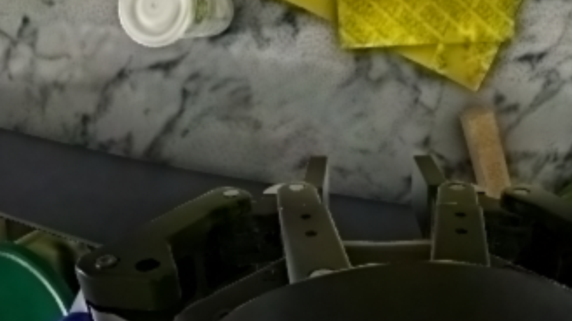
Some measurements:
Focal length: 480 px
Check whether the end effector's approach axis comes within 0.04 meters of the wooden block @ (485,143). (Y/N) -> N
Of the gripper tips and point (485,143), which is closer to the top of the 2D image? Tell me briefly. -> Point (485,143) is closer to the top edge than the gripper tips.
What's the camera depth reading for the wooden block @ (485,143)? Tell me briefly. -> 0.255 meters from the camera.
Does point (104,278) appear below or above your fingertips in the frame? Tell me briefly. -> In the frame, point (104,278) is below the fingertips.
